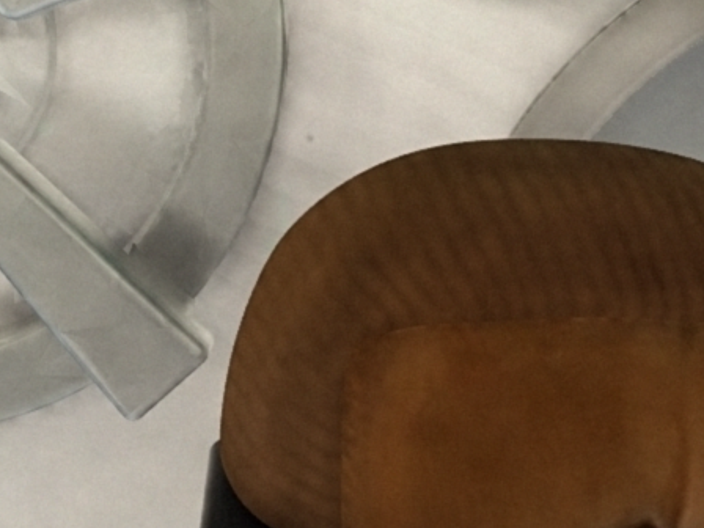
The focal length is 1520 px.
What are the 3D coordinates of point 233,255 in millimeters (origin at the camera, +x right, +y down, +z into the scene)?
(-20, -1, 259)

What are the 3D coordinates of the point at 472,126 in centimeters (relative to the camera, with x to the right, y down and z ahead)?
(2.0, -2.3, 25.5)

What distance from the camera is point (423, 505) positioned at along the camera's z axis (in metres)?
0.133

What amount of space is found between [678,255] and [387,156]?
0.118 m

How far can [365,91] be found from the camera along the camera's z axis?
25.2cm

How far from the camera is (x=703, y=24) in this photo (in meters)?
0.249

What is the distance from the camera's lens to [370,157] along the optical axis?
255mm

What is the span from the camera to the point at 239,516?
142mm

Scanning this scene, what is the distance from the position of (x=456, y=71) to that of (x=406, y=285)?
0.402 feet

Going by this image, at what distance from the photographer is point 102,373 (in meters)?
0.235

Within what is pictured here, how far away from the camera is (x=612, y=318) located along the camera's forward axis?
135 mm

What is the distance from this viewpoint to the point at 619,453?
0.134 m

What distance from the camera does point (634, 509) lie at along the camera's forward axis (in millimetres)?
135

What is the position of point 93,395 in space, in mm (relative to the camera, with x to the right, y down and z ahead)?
(-45, 23, 264)
